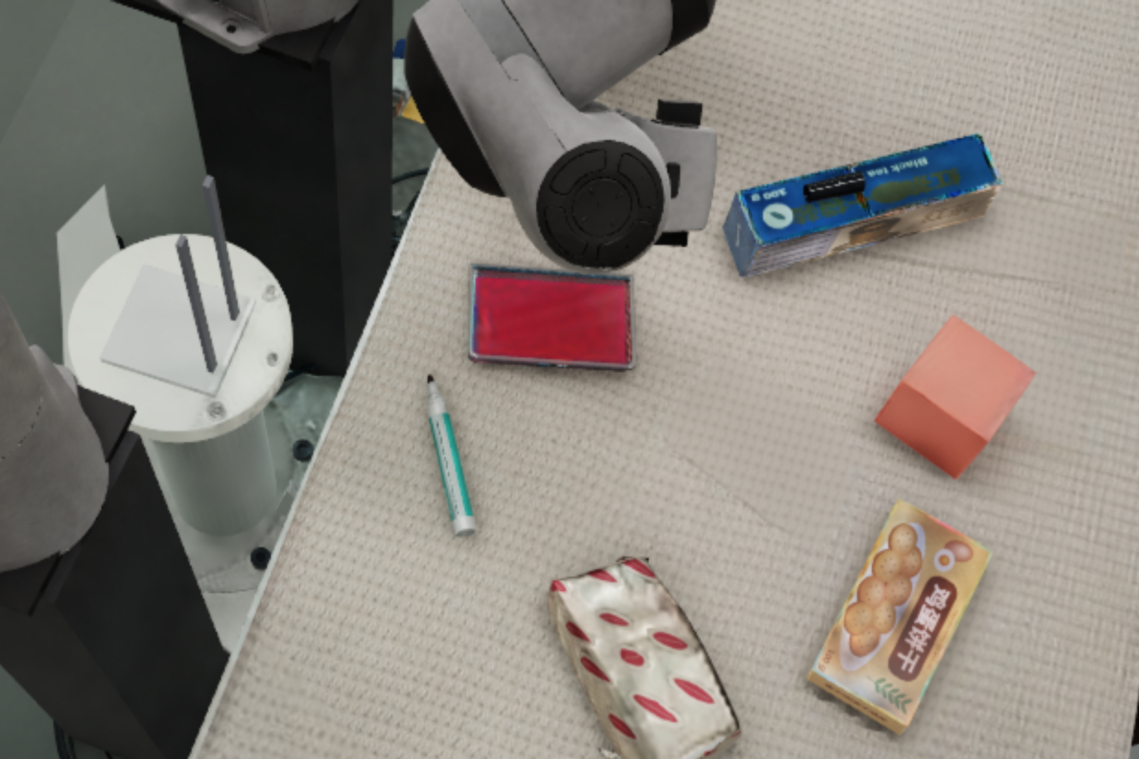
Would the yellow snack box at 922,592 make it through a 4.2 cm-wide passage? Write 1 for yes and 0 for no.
0
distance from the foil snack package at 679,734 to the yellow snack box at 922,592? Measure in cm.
21.2 cm.
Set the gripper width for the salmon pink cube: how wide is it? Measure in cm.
7.4 cm.
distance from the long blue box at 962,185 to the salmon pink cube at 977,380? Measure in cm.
17.7 cm.
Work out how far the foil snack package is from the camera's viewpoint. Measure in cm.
96.7 cm.
